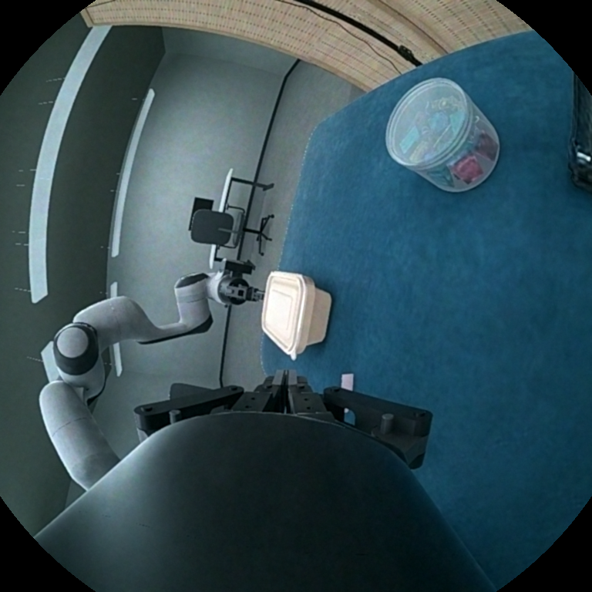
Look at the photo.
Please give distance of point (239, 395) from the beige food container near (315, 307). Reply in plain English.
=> Just about 274 mm.
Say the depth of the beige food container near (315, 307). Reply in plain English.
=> It's 381 mm away.
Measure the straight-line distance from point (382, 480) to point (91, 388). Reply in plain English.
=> Around 579 mm.
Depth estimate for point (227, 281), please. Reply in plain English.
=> The depth is 644 mm.
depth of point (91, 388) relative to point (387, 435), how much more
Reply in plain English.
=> Something like 281 mm.
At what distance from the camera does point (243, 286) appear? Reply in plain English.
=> 610 mm, roughly.
